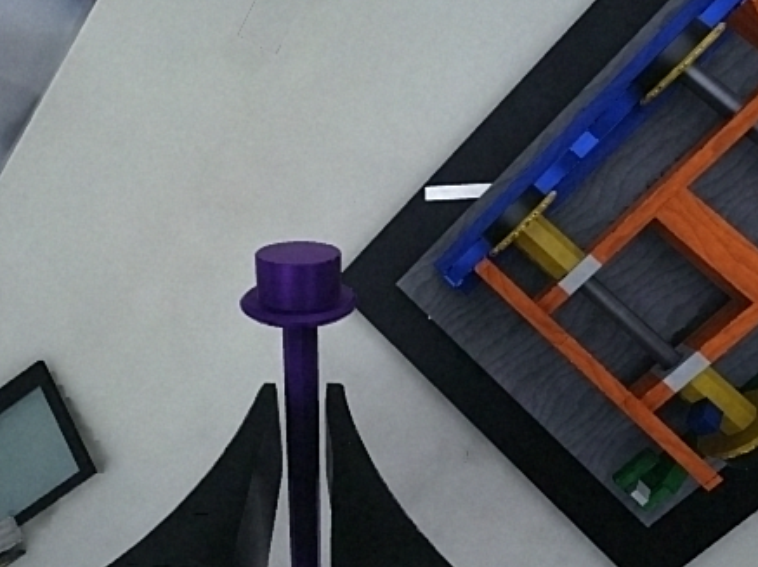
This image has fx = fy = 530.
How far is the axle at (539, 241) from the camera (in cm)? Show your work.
Physical size ~ 4.4 cm
Edges: (506, 208), (570, 272)
Apparent size = sqrt((570 - 506)**2 + (272 - 208)**2) = 91 px
Depth = focal length * physical size / apparent size = 530 * 4.4 / 91 = 25.6 cm
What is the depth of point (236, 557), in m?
0.09
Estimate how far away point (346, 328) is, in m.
0.34
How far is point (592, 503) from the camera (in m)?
0.30
